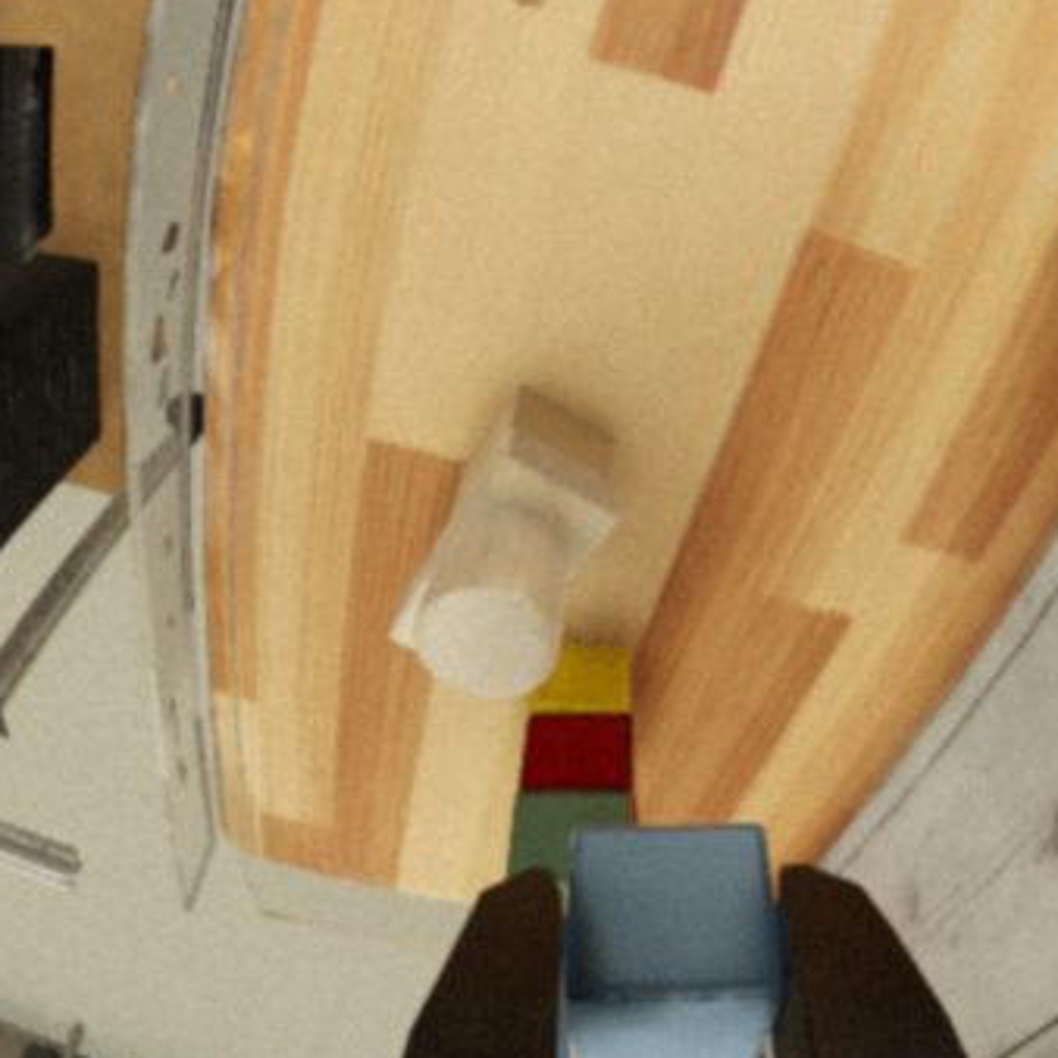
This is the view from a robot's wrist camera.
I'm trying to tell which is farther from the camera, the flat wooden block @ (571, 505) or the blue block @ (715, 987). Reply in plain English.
Seen from the camera, of the flat wooden block @ (571, 505) and the blue block @ (715, 987) the further one is the flat wooden block.

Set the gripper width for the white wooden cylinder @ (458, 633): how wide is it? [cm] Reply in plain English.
The real width of the white wooden cylinder @ (458, 633) is roughly 2.7 cm.

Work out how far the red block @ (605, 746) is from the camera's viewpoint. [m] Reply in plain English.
The red block @ (605, 746) sits 0.226 m from the camera.

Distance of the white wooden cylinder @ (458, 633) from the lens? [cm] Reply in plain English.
The white wooden cylinder @ (458, 633) appears at a camera distance of 15.8 cm.

